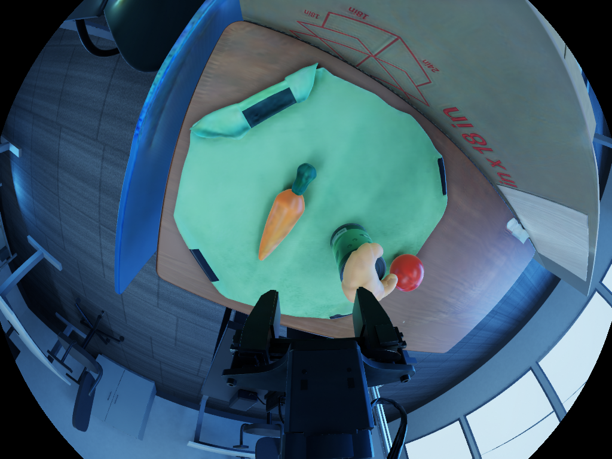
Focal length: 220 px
Tell me how far it is between the power supply brick at (239, 402) and pixel (314, 277). (in centimeters) Just the number. -> 54.5
is the power supply brick at (239, 402) nearer to camera compared to the orange carrot at (285, 208)
True or false? -> false
Using depth, how far is the red round toy fruit at (410, 280) from the orange carrot at (285, 208)? (in centimeters) Just the number. -> 16.1
How far is pixel (290, 76) from the curved toy food at (364, 277)? (in centimeters) Just the number. -> 18.3
Let me check the distance from pixel (494, 178) to pixel (405, 355). (in centimeters) Just the number. -> 54.0
what depth is the red round toy fruit at (410, 280) at
(in centimeters) Just the number. -> 22.8
how far between pixel (129, 158) and pixel (128, 299)
(in centimeters) Just the number. -> 163.5
